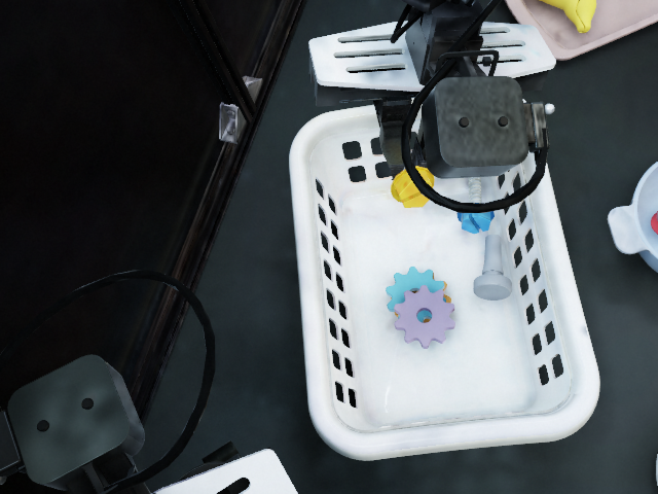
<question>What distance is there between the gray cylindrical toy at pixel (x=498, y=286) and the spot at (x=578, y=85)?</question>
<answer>approximately 0.236 metres</answer>
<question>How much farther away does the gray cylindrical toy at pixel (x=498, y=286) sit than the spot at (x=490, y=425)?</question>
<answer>approximately 0.113 metres</answer>
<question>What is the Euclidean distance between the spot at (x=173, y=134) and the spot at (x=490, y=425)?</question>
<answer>approximately 0.356 metres</answer>
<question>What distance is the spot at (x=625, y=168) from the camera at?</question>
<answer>approximately 0.593 metres</answer>
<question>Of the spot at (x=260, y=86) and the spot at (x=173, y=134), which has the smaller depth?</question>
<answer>the spot at (x=173, y=134)</answer>
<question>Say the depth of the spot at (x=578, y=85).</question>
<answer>approximately 0.630 metres</answer>
